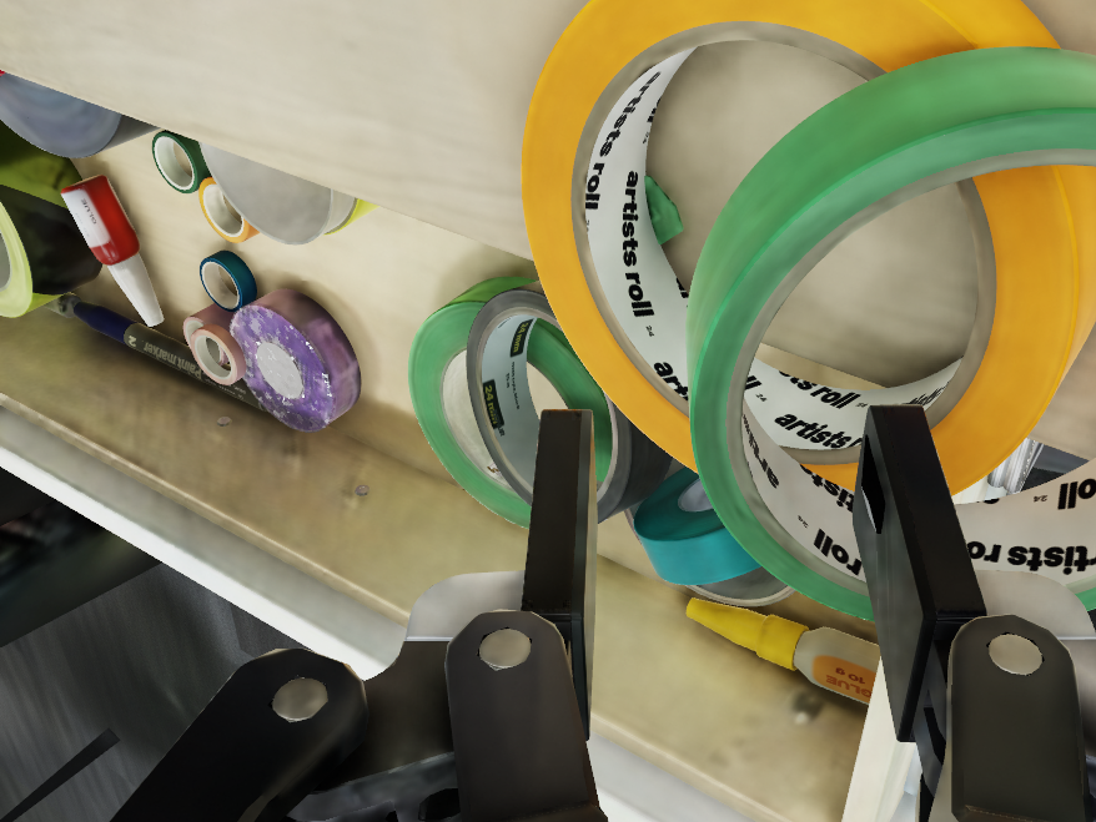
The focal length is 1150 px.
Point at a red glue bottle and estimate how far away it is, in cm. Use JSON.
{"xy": [99, 205], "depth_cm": 61.6}
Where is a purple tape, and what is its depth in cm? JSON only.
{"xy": [303, 364], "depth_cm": 57.4}
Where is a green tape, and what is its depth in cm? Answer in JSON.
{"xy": [1012, 114], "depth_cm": 13.9}
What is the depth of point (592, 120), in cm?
20.6
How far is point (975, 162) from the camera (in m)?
0.143
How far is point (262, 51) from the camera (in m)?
0.281
